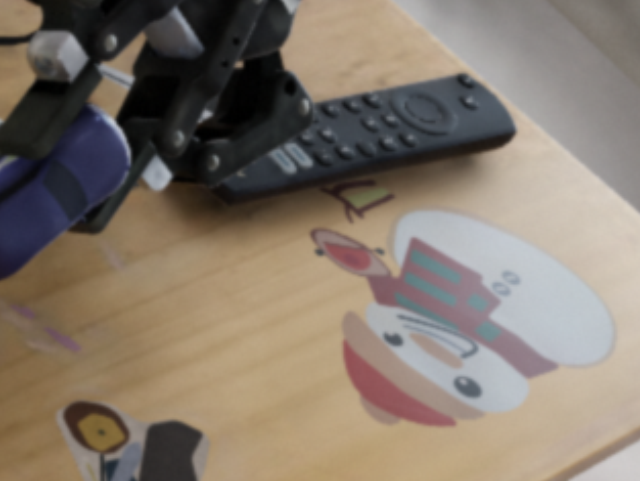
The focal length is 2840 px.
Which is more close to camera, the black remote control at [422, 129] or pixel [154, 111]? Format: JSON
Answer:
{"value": "pixel [154, 111]"}
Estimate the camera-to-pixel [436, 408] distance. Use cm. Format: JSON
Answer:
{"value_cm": 99.6}
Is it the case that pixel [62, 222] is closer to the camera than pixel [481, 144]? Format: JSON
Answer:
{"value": true}
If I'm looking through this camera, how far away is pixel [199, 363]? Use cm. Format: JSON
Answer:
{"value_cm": 96.4}
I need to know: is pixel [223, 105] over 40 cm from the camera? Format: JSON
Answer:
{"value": true}
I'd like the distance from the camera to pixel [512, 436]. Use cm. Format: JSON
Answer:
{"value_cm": 100.1}
